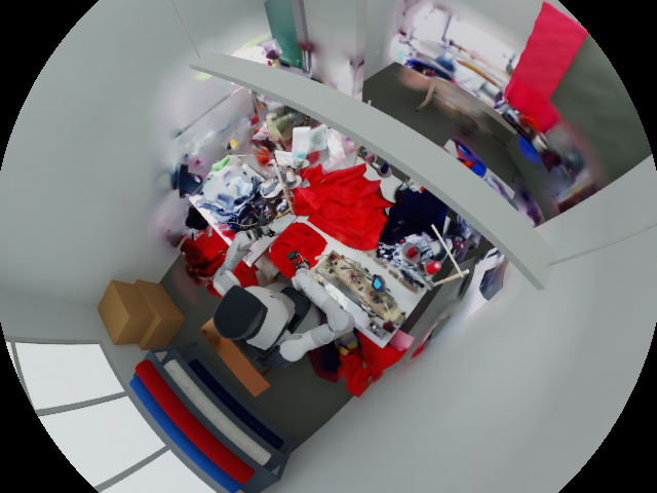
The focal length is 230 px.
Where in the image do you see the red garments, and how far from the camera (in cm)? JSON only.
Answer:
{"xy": [339, 189], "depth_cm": 146.7}

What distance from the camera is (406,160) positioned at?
1.333ft

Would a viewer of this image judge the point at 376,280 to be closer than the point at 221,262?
Yes

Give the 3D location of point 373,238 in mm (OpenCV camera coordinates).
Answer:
(292, -50, 1497)

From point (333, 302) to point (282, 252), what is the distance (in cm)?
62.1

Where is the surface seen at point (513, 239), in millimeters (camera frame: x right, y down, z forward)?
(363, -13, 354)

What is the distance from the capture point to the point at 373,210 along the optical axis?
1.511 metres

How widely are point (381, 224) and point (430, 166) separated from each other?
44.11 inches

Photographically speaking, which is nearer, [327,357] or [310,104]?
[310,104]

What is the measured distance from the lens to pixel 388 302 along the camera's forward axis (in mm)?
1222

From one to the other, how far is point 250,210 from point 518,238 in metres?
1.439

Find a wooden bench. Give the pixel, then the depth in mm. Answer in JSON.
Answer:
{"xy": [240, 364], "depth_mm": 1594}

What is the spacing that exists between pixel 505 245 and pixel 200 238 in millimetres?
2471

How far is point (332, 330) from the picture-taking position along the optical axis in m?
1.010

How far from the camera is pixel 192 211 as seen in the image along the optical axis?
77.21 inches

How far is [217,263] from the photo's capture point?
2.108 metres

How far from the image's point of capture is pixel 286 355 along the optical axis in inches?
40.49

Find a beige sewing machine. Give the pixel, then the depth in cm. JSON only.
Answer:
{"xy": [359, 292], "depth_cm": 125.0}

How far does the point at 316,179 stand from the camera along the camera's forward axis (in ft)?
4.922

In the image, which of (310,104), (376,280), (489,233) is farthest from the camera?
(376,280)
